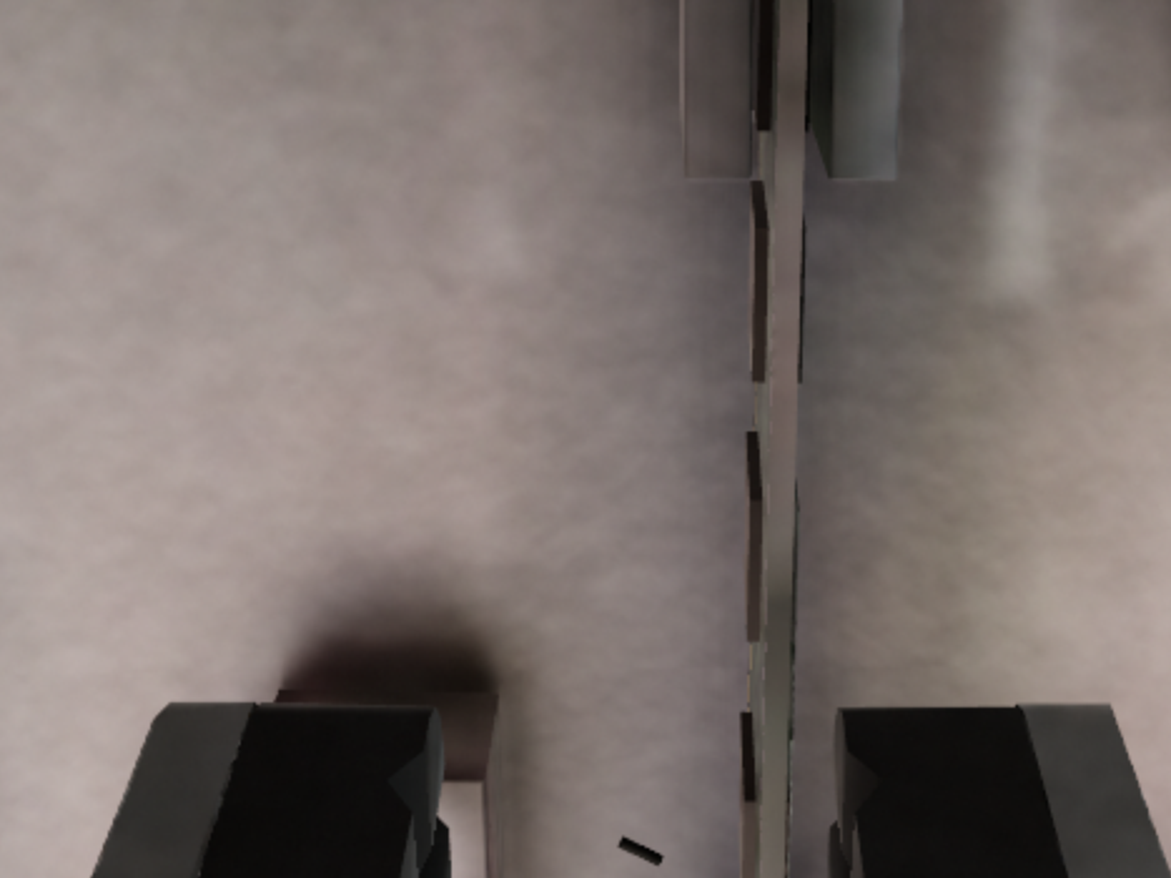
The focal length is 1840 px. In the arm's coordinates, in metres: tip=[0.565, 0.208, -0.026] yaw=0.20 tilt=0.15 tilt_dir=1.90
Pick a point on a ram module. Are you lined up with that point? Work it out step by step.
Ram module: at (773, 716)
Spot straight below the gripper: (657, 504)
Error right in the picture ≈ 0.007 m
Error up in the picture ≈ 0.001 m
Picture right, in the arm's axes = (cos(yaw), sin(yaw)) = (cos(0.20), sin(0.20)) = (0.980, 0.199)
Picture up, in the arm's axes = (-sin(yaw), cos(yaw)) = (-0.199, 0.980)
Move = error right · picture right + error up · picture up = 0.007 · (0.980, 0.199) + 0.001 · (-0.199, 0.980) = (0.007, 0.002) m
Goal = tip + move = (0.565, 0.208) + (0.007, 0.002) = (0.572, 0.210) m
Length of the move = √(0.007² + 0.002²) = 0.007 m
Lined up (within 0.02 m)? 0.007 < 0.02, so yes
